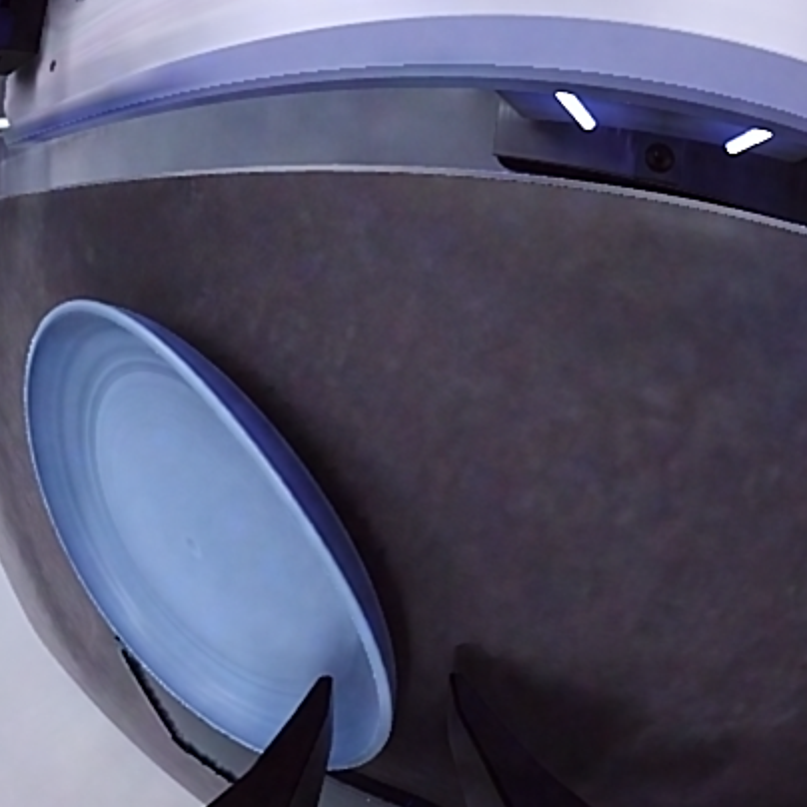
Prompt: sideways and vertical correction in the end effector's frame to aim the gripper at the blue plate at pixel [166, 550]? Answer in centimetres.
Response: 9.5 to the left / 2.1 down

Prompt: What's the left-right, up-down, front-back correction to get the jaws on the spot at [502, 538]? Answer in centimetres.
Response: 2.5 to the right / 3.8 up / 1.4 forward

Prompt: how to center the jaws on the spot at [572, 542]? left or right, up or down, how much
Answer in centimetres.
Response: 4.0 to the right / 4.1 up

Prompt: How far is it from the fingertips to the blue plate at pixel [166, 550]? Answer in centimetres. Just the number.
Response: 12.1

